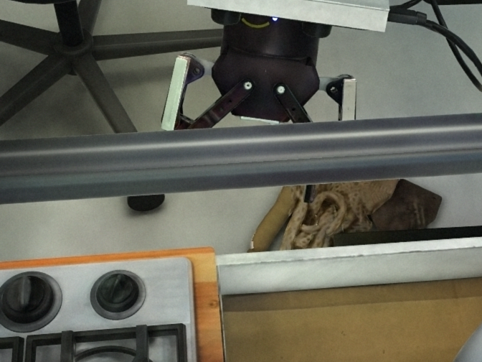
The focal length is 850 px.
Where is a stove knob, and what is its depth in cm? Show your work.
Pixel: (29, 296)
Edges: (7, 318), (45, 280)
Size in the image = √((45 - 7)² + (318 - 280)²) = 54 px
Real size ≈ 4.6 cm
Depth = focal length · real size / size in the image = 850 · 4.6 / 54 = 72.4 cm
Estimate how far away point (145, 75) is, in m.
1.71
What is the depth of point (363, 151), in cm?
27.6
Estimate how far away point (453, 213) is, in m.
1.55
